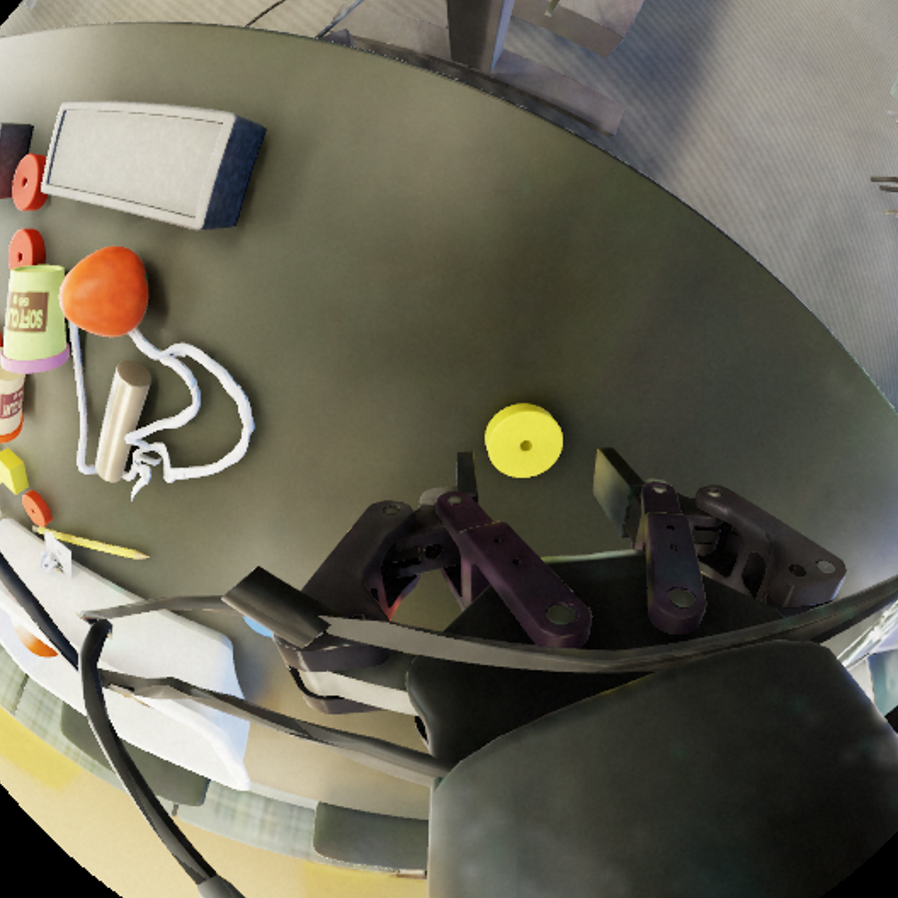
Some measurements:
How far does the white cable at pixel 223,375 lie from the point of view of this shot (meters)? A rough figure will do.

Maybe 0.18 meters.

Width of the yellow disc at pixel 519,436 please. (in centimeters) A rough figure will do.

Probably around 4 centimeters.

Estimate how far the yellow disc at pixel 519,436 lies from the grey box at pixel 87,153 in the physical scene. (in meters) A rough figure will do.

About 0.26 meters, straight-line.

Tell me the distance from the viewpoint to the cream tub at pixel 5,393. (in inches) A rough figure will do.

It's 6 inches away.

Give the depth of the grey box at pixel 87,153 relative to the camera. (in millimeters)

The grey box at pixel 87,153 sits about 110 millimeters away.

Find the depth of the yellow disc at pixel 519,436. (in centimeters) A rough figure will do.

Roughly 19 centimeters from the viewpoint.

